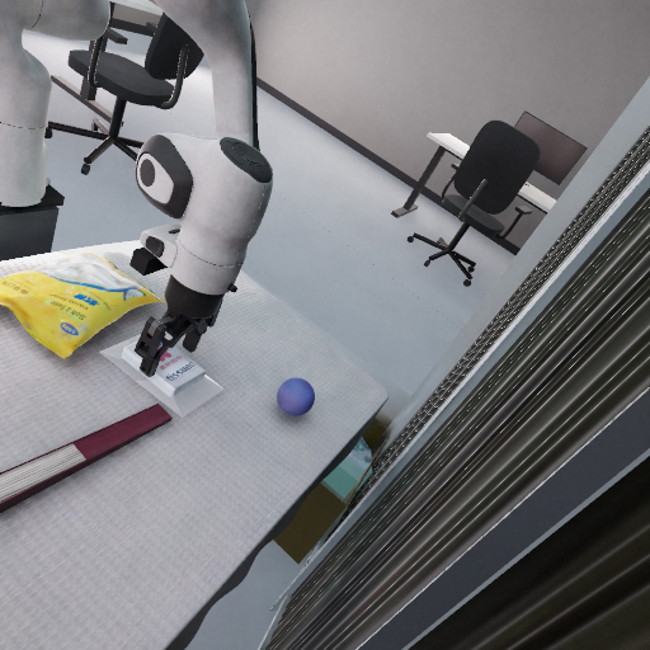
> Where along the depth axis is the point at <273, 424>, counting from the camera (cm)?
77.7 cm
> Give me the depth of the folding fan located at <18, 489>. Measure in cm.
51.2 cm
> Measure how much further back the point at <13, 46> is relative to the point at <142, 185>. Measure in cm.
12.4 cm
